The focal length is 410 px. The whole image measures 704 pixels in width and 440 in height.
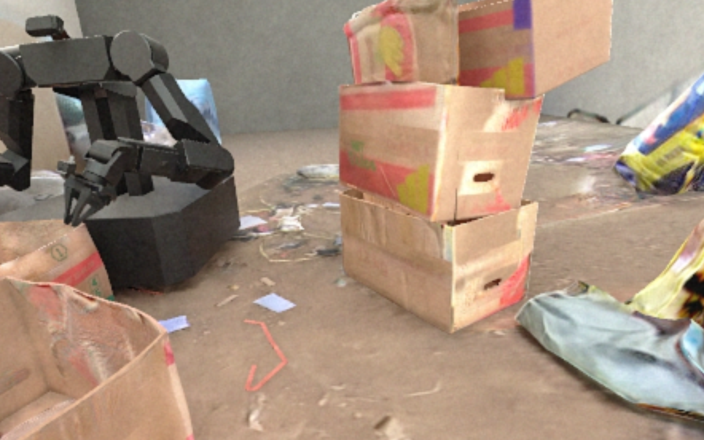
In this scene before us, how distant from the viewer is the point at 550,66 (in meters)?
0.819

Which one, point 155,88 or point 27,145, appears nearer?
point 155,88

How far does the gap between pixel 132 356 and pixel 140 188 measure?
89.5cm

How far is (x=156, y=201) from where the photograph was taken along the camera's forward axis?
123.1 centimetres

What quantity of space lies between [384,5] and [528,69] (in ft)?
1.044

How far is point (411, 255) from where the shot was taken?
96.4 centimetres

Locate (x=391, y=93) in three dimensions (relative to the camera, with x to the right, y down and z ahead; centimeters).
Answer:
(7.7, -26.6, 88.4)

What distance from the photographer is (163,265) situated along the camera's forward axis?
1113mm

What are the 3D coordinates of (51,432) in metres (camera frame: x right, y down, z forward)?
(-0.283, 0.200, 0.355)

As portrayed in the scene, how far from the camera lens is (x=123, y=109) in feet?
4.074

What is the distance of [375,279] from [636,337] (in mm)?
555

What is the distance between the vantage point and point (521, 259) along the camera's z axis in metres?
1.011

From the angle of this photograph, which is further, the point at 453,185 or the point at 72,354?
the point at 453,185

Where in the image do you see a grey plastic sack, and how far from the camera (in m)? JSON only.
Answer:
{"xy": [680, 367], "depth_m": 0.709}

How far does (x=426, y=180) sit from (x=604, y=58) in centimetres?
45.7

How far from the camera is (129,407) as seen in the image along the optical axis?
1.427 feet

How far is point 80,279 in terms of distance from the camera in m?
0.892

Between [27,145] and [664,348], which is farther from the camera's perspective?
[27,145]
